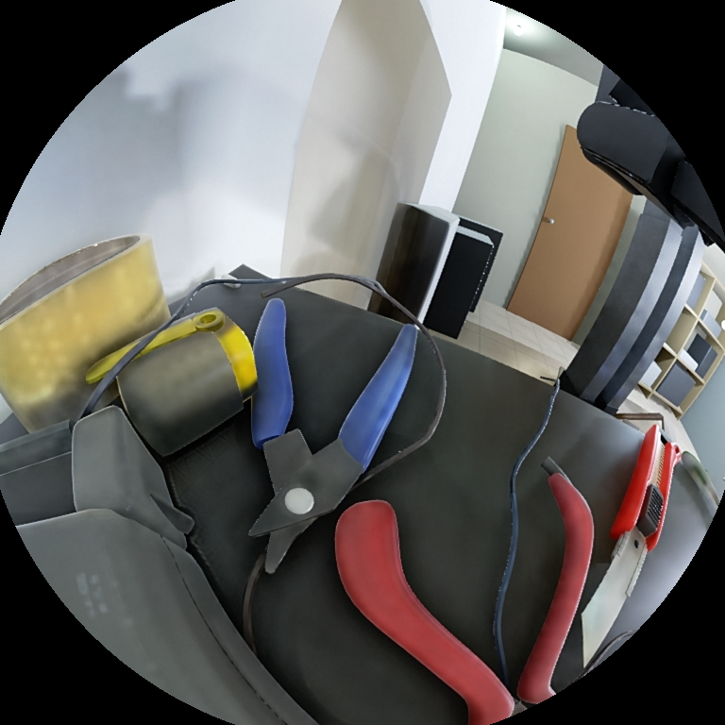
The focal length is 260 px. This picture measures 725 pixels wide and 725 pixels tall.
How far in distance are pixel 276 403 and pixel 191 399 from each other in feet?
0.10

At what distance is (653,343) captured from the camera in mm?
263

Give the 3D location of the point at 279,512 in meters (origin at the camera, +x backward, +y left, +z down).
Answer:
(-0.057, 0.021, 0.038)

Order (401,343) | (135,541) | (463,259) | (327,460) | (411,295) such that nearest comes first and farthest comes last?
(135,541) → (327,460) → (401,343) → (411,295) → (463,259)

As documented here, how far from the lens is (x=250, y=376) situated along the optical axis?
3.16 inches

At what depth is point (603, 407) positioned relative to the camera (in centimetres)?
36.7

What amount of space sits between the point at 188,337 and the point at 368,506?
6.9cm

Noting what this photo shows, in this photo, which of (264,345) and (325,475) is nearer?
(325,475)

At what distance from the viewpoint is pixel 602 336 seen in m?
0.33

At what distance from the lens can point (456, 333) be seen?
1.64m

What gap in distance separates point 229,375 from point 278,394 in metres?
0.02

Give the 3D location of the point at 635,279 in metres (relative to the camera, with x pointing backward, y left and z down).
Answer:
(-0.245, -0.437, -0.132)

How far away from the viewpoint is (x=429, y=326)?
169.2cm

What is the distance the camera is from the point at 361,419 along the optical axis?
8.6 cm

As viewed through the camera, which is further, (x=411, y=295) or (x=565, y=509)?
(x=411, y=295)

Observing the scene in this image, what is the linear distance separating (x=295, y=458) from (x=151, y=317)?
77 mm

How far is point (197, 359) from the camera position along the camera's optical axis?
0.06 meters
